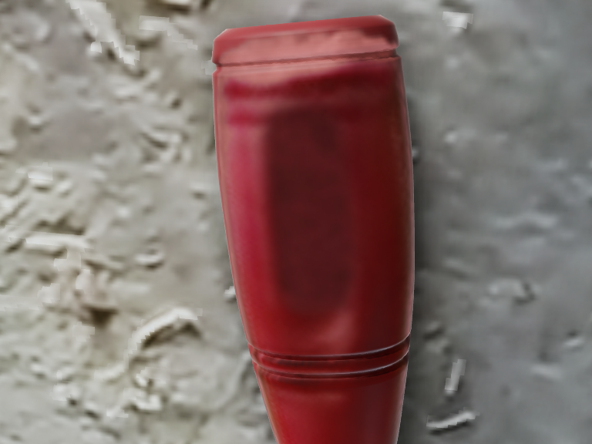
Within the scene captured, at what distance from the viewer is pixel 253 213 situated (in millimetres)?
120

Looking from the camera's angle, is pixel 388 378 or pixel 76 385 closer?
pixel 388 378

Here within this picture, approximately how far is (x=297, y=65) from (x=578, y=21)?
61mm

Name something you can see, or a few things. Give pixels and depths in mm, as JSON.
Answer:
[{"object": "red handled chisel", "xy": [346, 253], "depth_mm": 120}]

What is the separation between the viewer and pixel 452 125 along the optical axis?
13.9 centimetres

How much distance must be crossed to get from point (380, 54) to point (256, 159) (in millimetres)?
28

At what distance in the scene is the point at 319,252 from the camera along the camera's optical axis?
0.120 m

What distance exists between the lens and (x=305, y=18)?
135 mm

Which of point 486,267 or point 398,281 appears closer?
point 398,281

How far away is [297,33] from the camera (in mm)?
111

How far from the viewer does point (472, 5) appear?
0.132 meters

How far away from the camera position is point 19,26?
13.8 cm

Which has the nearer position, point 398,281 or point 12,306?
point 398,281

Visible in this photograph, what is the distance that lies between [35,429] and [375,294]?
96mm

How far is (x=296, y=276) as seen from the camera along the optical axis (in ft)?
0.402

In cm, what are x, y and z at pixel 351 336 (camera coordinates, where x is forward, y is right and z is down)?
(12.4, 1.0, 2.1)

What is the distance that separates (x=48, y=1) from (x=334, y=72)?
65 millimetres

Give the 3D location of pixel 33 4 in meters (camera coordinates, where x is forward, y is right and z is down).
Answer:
(0.137, -0.054, -0.045)
